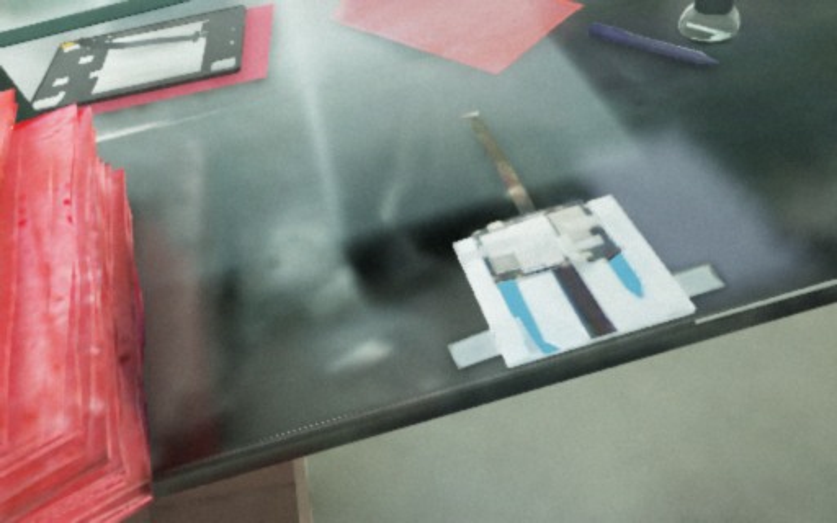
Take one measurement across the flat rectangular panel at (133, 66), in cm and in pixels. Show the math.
True span ~ 27.8 cm
Edge pixels: (37, 86), (269, 38)
Span in the image = sqrt((269 - 37)**2 + (86 - 38)**2) = 237 px
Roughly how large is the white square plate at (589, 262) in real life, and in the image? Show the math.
True span ~ 12.9 cm
Edge pixels: (479, 301), (653, 250)
Span in the image = sqrt((653 - 479)**2 + (301 - 250)**2) = 181 px
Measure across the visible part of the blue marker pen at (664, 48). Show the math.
True span ~ 13.2 cm
Edge pixels: (588, 27), (718, 63)
Span in the image = sqrt((718 - 588)**2 + (63 - 27)**2) = 135 px
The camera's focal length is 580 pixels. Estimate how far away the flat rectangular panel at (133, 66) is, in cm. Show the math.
Distance = focal length * true span / span in the image = 580 * 27.8 / 237 = 68.0 cm
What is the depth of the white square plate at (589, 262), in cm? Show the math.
Distance = focal length * true span / span in the image = 580 * 12.9 / 181 = 41.3 cm
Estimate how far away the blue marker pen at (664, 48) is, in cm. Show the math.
Distance = focal length * true span / span in the image = 580 * 13.2 / 135 = 56.7 cm
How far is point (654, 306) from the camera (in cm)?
37.8
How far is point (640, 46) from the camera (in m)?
0.570
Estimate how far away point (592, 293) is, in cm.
39.1
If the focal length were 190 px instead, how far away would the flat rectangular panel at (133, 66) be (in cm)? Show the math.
Distance = focal length * true span / span in the image = 190 * 27.8 / 237 = 22.3 cm
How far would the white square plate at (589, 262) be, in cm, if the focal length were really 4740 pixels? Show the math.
Distance = focal length * true span / span in the image = 4740 * 12.9 / 181 = 337.8 cm
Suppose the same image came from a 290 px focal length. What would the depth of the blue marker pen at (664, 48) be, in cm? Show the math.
Distance = focal length * true span / span in the image = 290 * 13.2 / 135 = 28.4 cm
